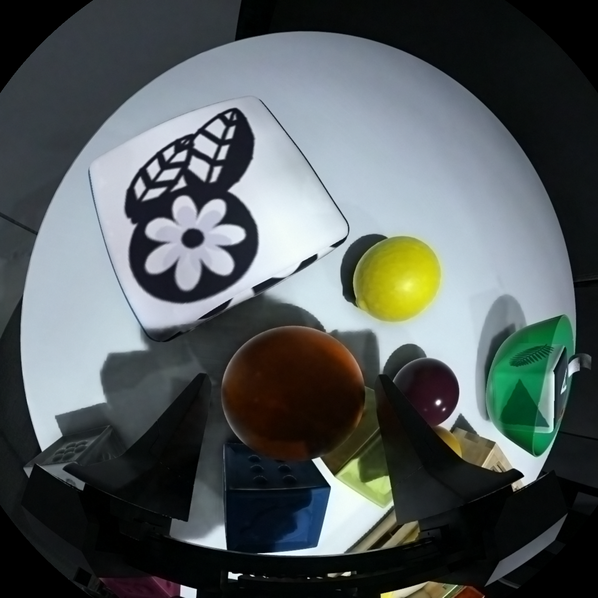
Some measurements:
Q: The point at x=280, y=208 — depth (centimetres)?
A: approx. 7.9 centimeters
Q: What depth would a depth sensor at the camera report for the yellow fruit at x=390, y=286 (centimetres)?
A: approx. 13.0 centimeters
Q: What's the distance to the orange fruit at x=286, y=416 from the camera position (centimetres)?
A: approx. 8.7 centimeters
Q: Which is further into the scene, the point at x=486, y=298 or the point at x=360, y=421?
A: the point at x=486, y=298
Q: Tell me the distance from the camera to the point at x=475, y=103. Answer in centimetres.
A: approx. 29.2 centimeters
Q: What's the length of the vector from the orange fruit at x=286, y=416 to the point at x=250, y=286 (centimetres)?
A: approx. 5.0 centimeters
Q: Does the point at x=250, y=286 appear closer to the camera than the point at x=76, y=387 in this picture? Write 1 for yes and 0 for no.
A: 1
